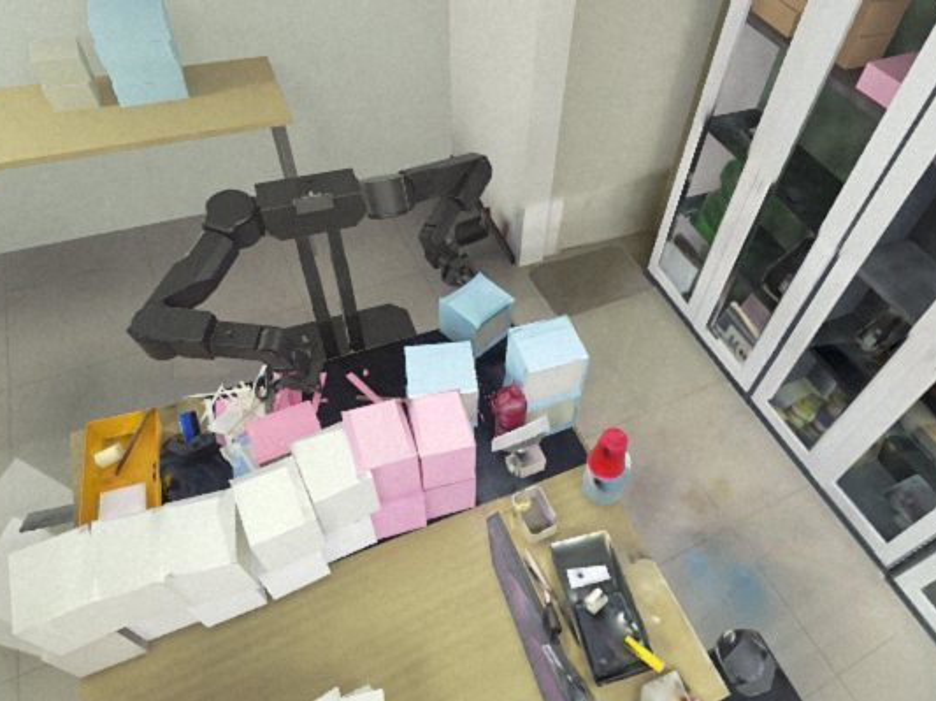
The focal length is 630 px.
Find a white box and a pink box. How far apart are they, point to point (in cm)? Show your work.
White box: pixel (202, 575), depth ~ 115.5 cm
Pink box: pixel (436, 417), depth ~ 138.7 cm
Gap across the image ~ 47.4 cm
Depth gap = 138.7 - 115.5 = 23.2 cm
Total distance = sqrt(gap across the image**2 + depth gap**2) = sqrt(47.4**2 + 23.2**2) = 52.8 cm
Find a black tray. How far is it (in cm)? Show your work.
Pixel: (597, 564)
Edges: (571, 617), (631, 596)
Apparent size = sqrt((631 - 571)**2 + (617 - 596)**2) = 64 px
Actual size ~ 14.8 cm
Distance = focal length * actual size / apparent size = 630 * 14.8 / 64 = 145.7 cm
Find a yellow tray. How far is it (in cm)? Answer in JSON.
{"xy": [144, 445], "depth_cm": 161.7}
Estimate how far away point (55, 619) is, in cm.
107.4
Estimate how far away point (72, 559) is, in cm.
113.2
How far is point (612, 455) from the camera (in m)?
1.455
